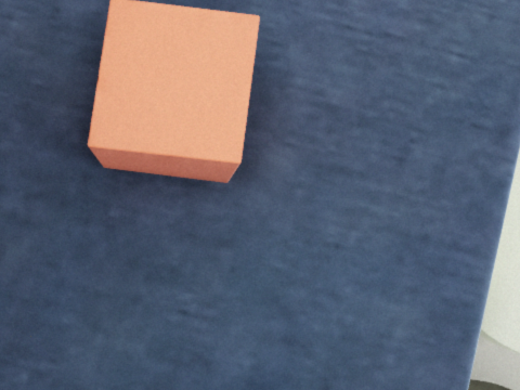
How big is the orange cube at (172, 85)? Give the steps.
Physical size ≈ 4.3 cm
Edges: (161, 174), (183, 6)
Size in pixels = √((183 − 161)² + (174 − 6)²) = 169 px
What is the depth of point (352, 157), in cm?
18.0
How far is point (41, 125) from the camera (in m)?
0.177
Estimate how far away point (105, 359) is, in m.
0.170
